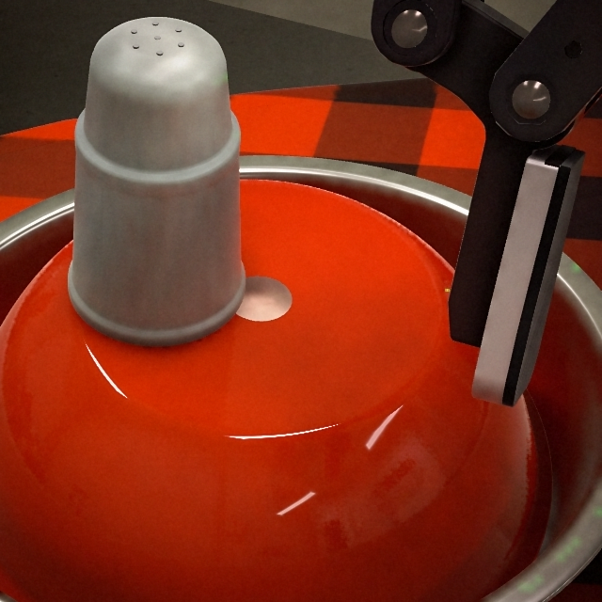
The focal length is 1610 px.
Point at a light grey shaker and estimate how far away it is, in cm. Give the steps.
Position in the image: (187, 224)
Edges: (156, 16), (156, 347)
Span in the image = 347 - 16 = 331 px
Real span: about 7.8 cm
Depth = focal length * real span / span in the image = 1610 * 7.8 / 331 = 37.9 cm
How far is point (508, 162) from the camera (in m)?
0.230
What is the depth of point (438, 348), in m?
0.385
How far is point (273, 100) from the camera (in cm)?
64.9
